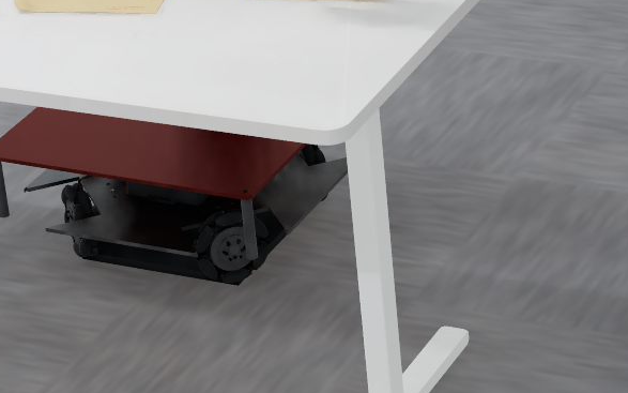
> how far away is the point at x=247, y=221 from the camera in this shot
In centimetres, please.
493cm
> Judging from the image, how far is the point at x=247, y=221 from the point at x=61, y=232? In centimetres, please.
40cm
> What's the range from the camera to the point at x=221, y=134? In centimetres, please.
512cm
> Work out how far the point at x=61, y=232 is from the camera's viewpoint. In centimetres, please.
513cm
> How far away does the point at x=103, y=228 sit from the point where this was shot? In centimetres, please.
512cm
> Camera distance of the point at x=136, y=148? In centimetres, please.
510cm
